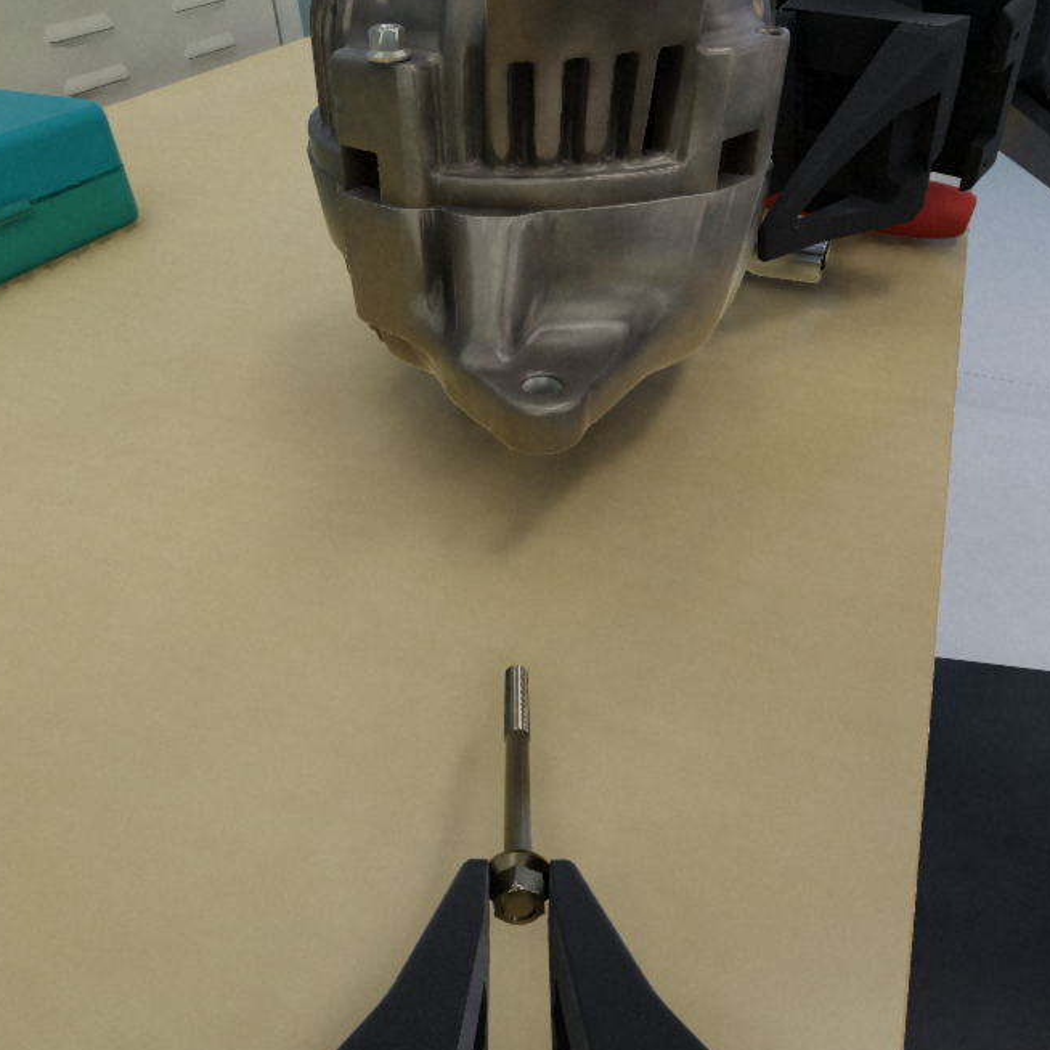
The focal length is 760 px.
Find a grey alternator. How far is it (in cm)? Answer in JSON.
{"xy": [572, 315], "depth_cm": 19.8}
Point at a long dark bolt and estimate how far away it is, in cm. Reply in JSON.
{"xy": [509, 870], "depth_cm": 10.3}
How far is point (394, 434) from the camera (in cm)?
27.1
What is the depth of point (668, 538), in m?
0.23
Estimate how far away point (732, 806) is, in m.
0.17
